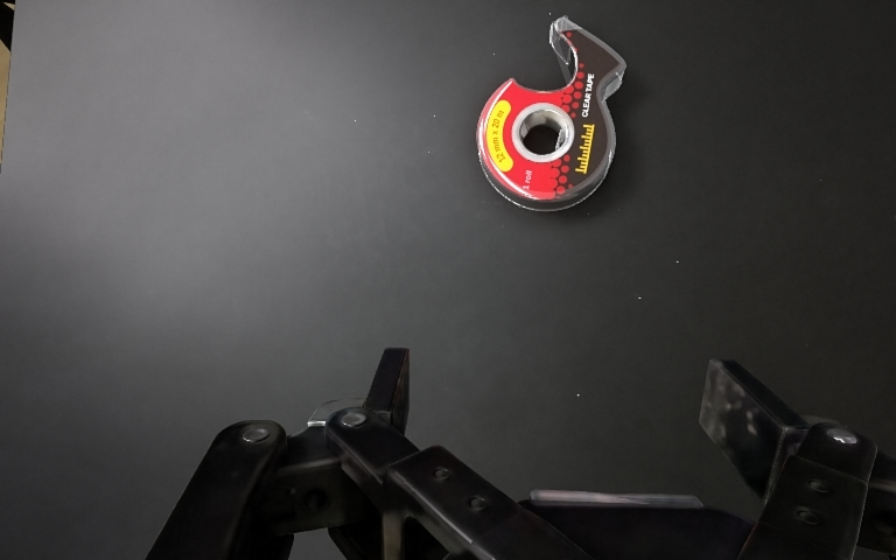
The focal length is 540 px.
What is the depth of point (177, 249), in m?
0.29
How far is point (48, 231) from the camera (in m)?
0.30
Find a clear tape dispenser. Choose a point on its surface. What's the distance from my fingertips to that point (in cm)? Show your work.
Where the fingertips would meet: pixel (548, 364), depth ≈ 17.0 cm
Clear tape dispenser: pixel (567, 174), depth ≈ 26.0 cm
Ahead = object depth − fingertip depth = 26.0 − 17.0 = 9.0 cm
Right of the fingertips ≈ 2.6 cm
Down from the fingertips ≈ -7.8 cm
Total distance = √(ahead² + right² + down²) = √(9.0² + 2.6² + (-7.8)²) = 12.2 cm
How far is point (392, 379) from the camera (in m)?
0.13
